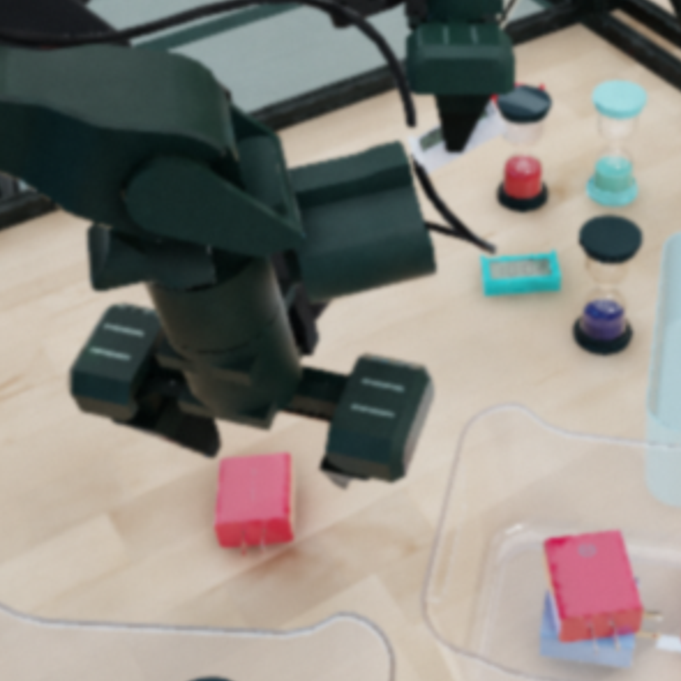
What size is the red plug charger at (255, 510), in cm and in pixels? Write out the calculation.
Real size: about 6.0 cm
Edge pixels: (255, 454), (255, 544)
Size in pixels = 544 - 454 = 90 px
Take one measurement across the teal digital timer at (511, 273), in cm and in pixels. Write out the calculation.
Real size: about 6.4 cm
Edge pixels: (482, 275), (560, 270)
Size in pixels = sqrt((560 - 482)^2 + (275 - 270)^2) = 78 px
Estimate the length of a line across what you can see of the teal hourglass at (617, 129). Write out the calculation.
Real size: about 11.0 cm
Edge pixels: (611, 205), (621, 81)
Size in pixels = sqrt((621 - 611)^2 + (205 - 81)^2) = 124 px
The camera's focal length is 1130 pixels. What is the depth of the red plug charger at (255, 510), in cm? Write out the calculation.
Depth = focal length * real size / size in pixels = 1130 * 6.0 / 90 = 75.3 cm
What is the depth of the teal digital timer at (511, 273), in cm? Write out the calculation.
Depth = focal length * real size / size in pixels = 1130 * 6.4 / 78 = 92.7 cm
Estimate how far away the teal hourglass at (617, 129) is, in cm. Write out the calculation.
Depth = focal length * real size / size in pixels = 1130 * 11.0 / 124 = 100.2 cm
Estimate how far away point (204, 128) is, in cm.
44.5
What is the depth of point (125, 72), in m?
0.455
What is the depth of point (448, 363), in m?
0.863
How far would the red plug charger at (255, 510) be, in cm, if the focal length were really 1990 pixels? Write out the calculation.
Depth = focal length * real size / size in pixels = 1990 * 6.0 / 90 = 132.7 cm
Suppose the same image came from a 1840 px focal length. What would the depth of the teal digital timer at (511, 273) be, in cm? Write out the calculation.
Depth = focal length * real size / size in pixels = 1840 * 6.4 / 78 = 151.0 cm
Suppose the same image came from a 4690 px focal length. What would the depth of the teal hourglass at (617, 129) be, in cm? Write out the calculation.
Depth = focal length * real size / size in pixels = 4690 * 11.0 / 124 = 416.0 cm
